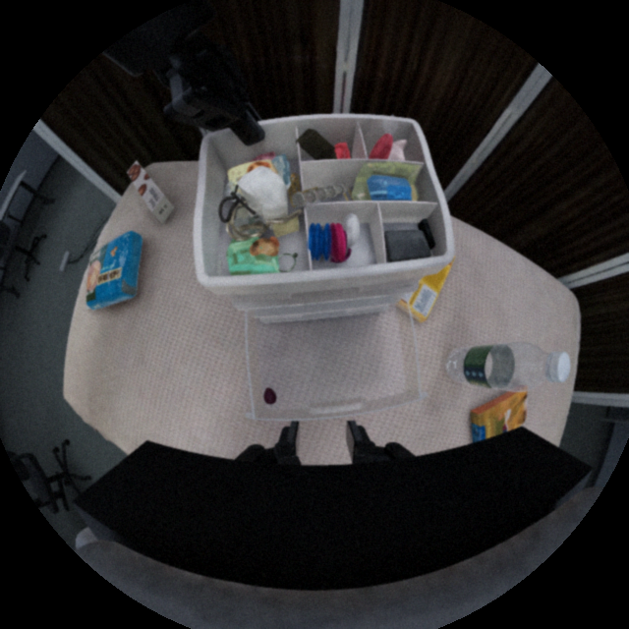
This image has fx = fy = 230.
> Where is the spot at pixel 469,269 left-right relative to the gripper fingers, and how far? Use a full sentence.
Laterally, the spot at pixel 469,269 lies away from the gripper tips by 299mm to the right.
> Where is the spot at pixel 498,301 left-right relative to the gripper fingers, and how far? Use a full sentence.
Laterally, the spot at pixel 498,301 lies away from the gripper tips by 372mm to the right.
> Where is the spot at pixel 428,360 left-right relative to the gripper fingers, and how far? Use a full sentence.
Laterally, the spot at pixel 428,360 lies away from the gripper tips by 188mm to the right.
